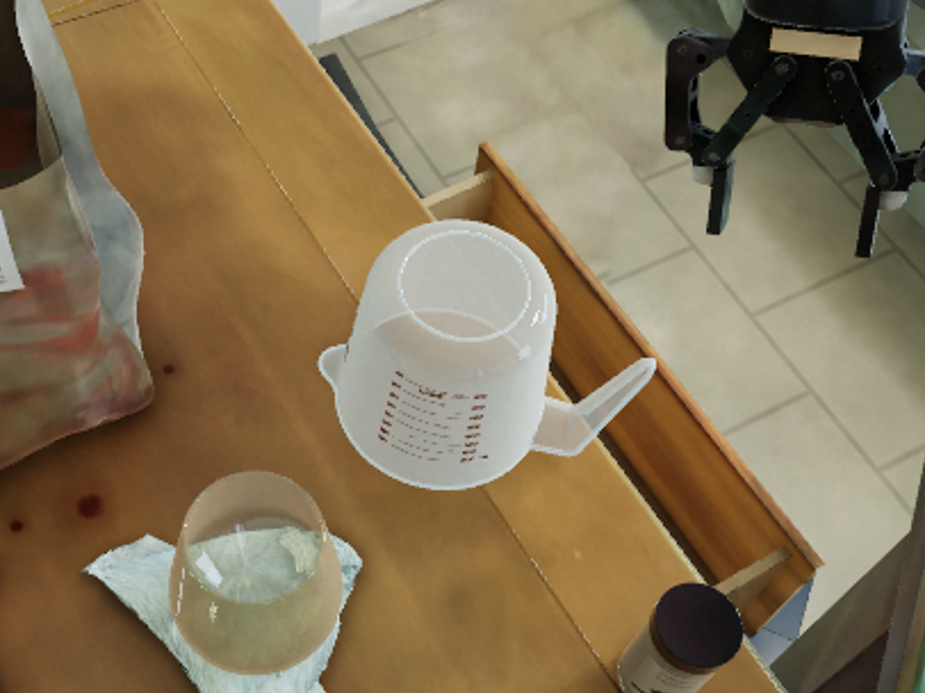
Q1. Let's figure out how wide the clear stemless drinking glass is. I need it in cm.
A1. 8.6

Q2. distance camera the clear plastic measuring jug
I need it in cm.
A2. 66.0

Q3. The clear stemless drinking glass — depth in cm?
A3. 69.5

